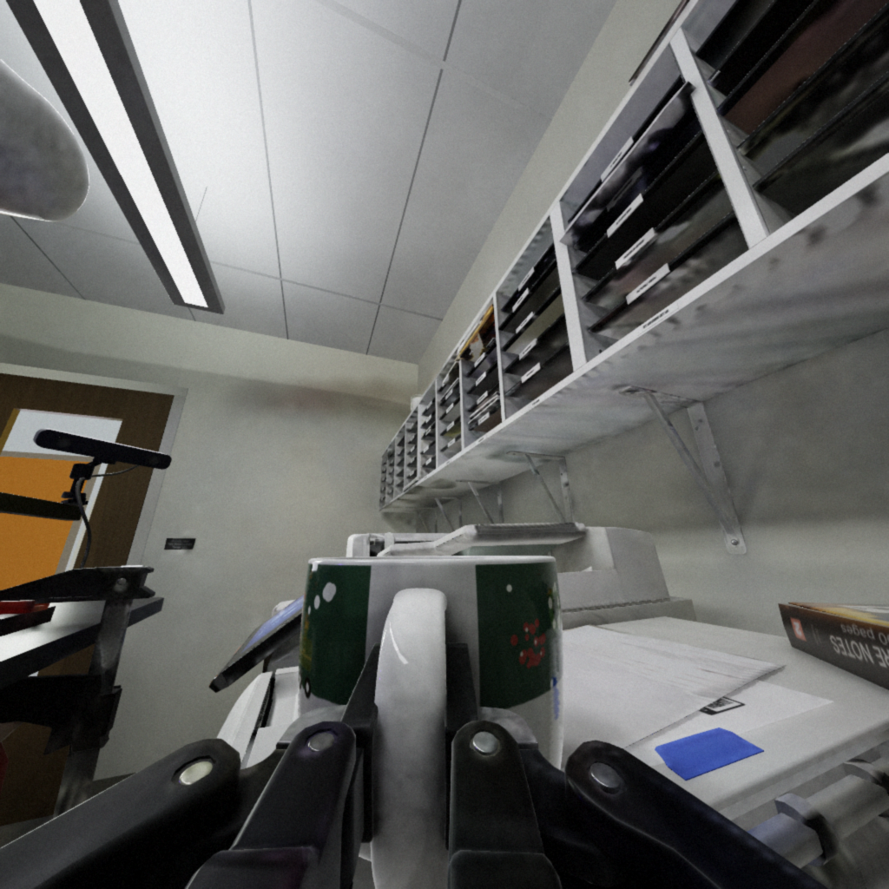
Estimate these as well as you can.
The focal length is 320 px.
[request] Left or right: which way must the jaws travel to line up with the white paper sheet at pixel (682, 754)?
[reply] right
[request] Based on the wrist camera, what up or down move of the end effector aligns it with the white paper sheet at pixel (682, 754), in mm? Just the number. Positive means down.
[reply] 79
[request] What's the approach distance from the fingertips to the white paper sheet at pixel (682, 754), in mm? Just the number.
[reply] 78
